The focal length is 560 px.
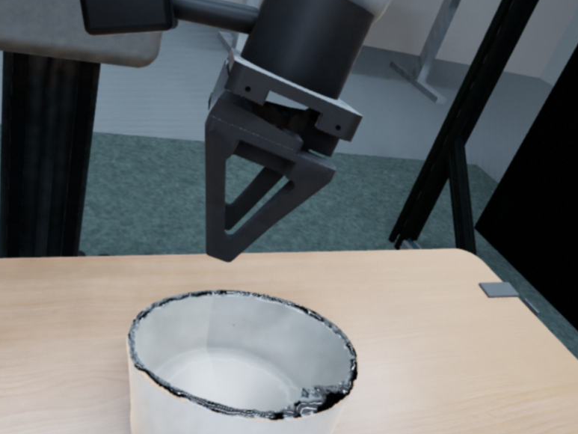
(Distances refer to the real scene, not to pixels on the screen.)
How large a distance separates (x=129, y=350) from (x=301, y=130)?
146 millimetres

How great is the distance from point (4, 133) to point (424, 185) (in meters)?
1.273

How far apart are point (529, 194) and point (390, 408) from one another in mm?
1631

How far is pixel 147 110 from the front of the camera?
2.111 meters

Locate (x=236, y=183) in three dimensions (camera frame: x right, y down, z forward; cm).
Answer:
(-17.3, -11.0, 183.9)

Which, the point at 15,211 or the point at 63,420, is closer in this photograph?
the point at 63,420

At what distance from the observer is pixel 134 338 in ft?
1.002

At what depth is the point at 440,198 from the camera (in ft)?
7.233

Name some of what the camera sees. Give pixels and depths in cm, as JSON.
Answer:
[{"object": "white bowl", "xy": [272, 402], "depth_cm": 36.9}]

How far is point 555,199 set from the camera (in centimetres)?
176.9

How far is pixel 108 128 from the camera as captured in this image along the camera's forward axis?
1.904 metres

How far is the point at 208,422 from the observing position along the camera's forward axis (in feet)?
0.877

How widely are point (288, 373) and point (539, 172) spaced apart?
1683 millimetres

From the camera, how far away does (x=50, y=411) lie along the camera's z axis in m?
0.333

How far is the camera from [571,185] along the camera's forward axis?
1.722 m

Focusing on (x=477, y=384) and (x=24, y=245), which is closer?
(x=477, y=384)

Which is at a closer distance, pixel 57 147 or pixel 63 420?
pixel 63 420

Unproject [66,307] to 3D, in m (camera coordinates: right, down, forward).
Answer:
(-0.162, 0.066, 0.402)
